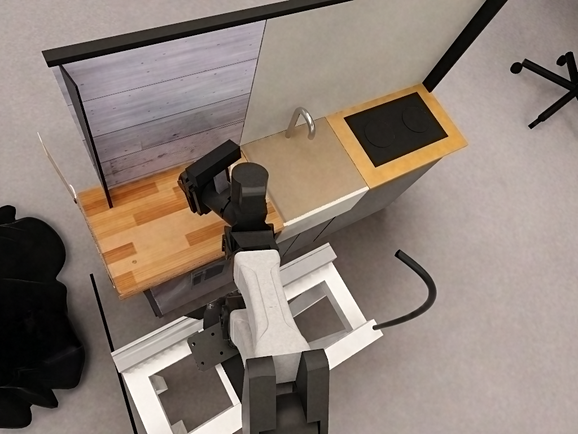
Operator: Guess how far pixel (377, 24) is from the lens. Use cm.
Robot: 84.1 centimetres
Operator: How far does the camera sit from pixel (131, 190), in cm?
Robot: 90.8 centimetres
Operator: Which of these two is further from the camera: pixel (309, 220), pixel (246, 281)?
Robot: pixel (309, 220)
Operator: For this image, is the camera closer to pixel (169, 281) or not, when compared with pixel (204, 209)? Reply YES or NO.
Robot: NO
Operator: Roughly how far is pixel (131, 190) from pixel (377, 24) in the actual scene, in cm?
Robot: 64.3 centimetres
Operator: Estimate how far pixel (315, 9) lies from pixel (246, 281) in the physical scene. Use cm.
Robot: 48.8 centimetres
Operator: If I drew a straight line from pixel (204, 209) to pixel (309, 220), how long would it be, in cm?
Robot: 37.1 centimetres
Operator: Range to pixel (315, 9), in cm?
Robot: 70.2 centimetres
